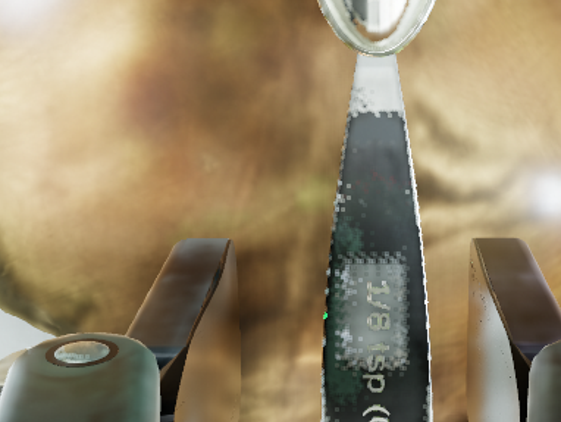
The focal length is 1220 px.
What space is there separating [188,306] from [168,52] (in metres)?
0.052

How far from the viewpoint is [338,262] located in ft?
0.489

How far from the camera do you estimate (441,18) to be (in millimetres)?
159

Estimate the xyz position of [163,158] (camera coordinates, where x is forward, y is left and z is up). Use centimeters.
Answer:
(15.7, 1.5, 0.7)

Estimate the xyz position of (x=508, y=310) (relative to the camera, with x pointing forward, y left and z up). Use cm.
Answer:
(11.3, -2.1, -0.9)

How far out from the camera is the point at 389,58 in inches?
5.82

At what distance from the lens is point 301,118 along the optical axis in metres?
0.154

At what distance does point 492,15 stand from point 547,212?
28mm

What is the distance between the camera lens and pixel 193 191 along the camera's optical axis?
0.513 feet

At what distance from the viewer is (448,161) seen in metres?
0.153

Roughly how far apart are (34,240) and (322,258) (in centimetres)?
3.6

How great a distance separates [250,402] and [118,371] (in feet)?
0.222

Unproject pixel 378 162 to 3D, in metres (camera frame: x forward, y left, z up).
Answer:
(0.148, -0.012, 0.006)

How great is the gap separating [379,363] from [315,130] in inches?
1.19

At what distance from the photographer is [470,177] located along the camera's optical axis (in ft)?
0.503

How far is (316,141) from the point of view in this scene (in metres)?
0.154

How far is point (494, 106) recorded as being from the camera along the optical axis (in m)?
0.156
